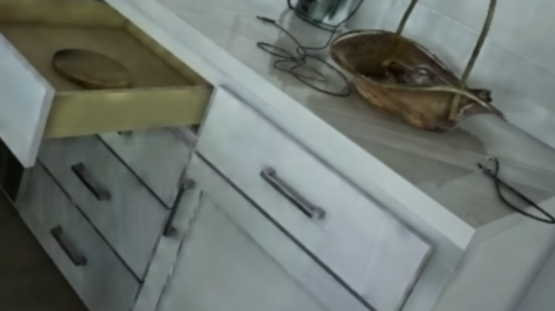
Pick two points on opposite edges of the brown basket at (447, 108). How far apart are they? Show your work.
Real span ≈ 29.3 cm
Edge pixels: (329, 53), (483, 40)
Span in the image = √((483 − 329)² + (53 − 40)²) = 155 px
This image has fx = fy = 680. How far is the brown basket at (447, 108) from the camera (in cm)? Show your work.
Depth = focal length × real span ÷ span in the image = 680 × 29.3 ÷ 155 = 128.5 cm
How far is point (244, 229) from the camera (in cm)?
135.9
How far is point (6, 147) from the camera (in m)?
2.029
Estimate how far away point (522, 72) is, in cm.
156.5
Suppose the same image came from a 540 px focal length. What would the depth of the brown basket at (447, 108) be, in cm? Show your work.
Depth = focal length × real span ÷ span in the image = 540 × 29.3 ÷ 155 = 102.1 cm
